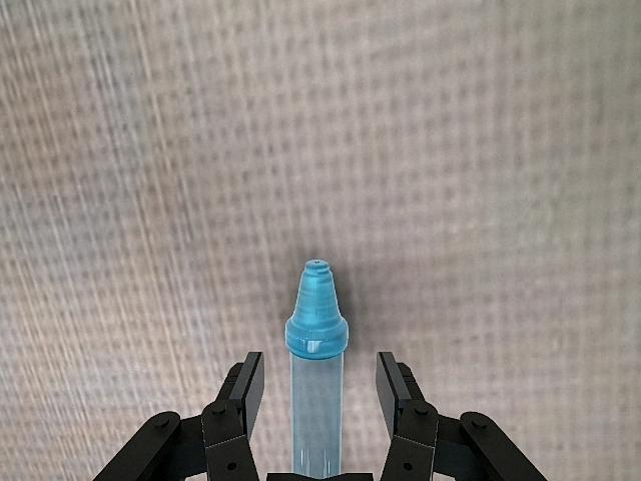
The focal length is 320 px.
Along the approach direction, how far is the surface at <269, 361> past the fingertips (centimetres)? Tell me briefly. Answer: 3.0 cm.
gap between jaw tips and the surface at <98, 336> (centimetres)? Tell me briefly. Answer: approx 14.9 cm
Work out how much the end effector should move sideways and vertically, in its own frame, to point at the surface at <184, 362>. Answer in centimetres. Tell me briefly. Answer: You'd move 8.5 cm to the left and 1.9 cm down.
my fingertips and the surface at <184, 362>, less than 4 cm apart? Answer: No
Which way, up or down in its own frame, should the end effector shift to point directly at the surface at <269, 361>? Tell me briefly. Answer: You'd move down.
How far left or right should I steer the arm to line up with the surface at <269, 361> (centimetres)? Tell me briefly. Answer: Estimate: 3.0 cm to the left.
